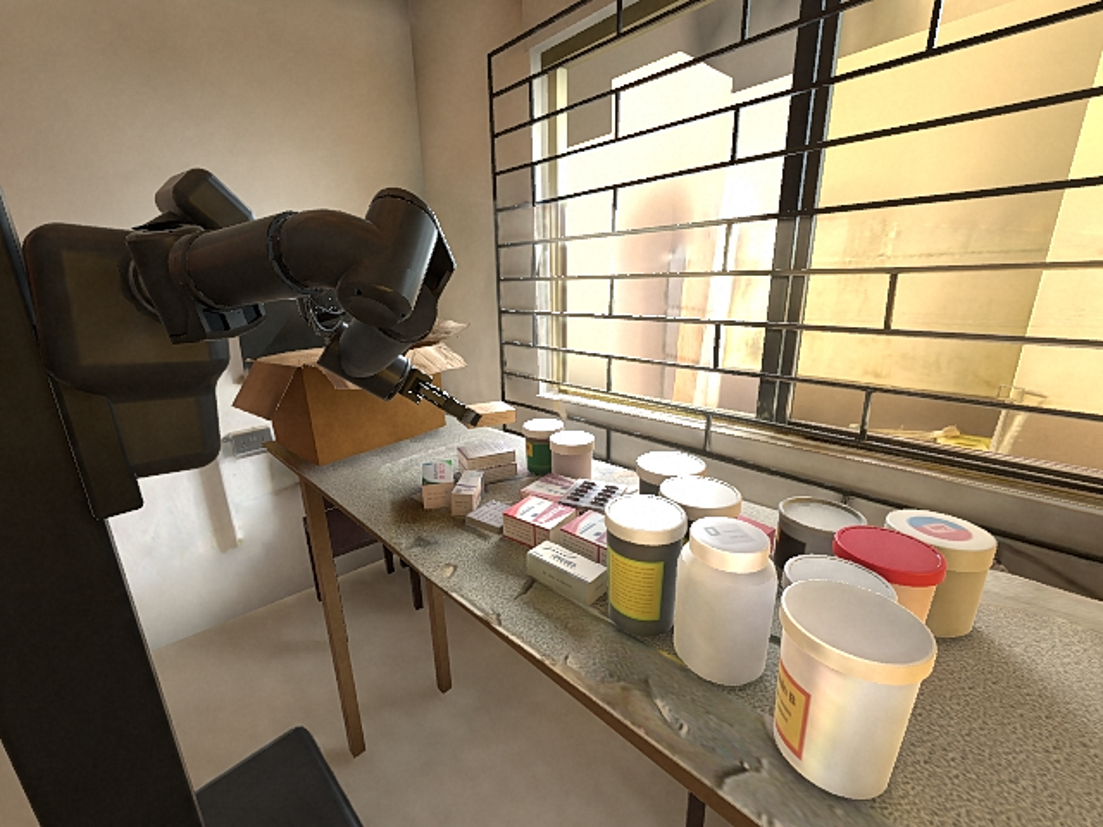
Please tell me the depth of the wide white pill jar near (722, 567) as seen from the camera. Roughly is fine. Write numbers in words. Answer: forty-one centimetres
Pick the nearer of the white tub near (855, 717) and the red white box near (540, 519). Answer: the white tub
how long is the wide white pill jar near (722, 567) actually, not in the image
Roughly is fine. Write numbers in words. Answer: fifteen centimetres
How much does the white tub near (855, 717) measure along its longest side? Roughly is fine. Write numbers in words. Answer: fifteen centimetres
Find the distance between the red-lidded tub near (897, 560) and the camera. Roughly is fine. Write numbers in words. Answer: forty-four centimetres
